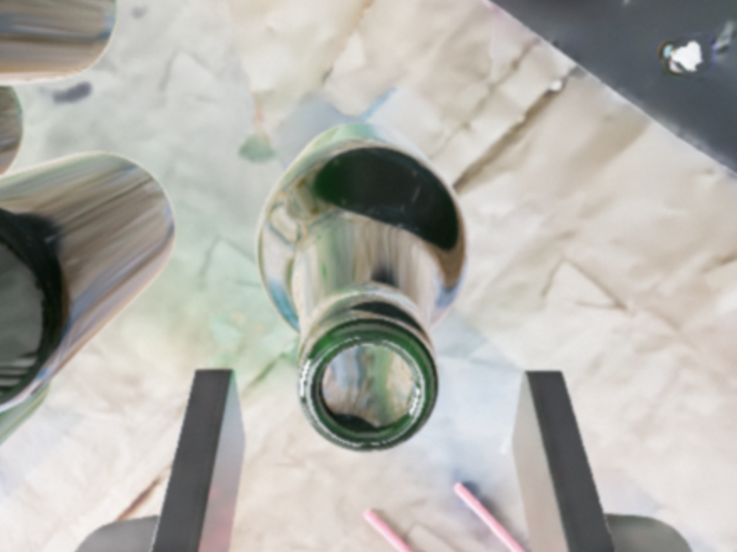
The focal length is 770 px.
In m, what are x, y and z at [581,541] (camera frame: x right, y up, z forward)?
(0.030, -0.038, 0.110)

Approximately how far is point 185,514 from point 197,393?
0.024m

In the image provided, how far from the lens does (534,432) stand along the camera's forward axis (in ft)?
0.422

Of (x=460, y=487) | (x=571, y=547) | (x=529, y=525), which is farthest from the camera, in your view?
(x=460, y=487)

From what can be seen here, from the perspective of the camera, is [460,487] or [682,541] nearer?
[682,541]

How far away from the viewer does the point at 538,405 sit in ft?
0.424

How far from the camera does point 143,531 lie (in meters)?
0.115

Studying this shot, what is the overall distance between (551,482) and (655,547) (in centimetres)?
1.7

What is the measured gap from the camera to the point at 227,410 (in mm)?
132

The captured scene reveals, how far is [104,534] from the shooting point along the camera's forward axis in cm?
11.5

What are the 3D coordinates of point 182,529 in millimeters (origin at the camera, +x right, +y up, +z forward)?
(-27, -37, 112)

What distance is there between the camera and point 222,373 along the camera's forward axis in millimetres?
135

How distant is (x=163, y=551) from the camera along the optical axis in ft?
0.357

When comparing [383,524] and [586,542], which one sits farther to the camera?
[383,524]

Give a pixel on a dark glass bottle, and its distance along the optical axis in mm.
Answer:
(388,239), 193 mm

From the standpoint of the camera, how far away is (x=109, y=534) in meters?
0.115
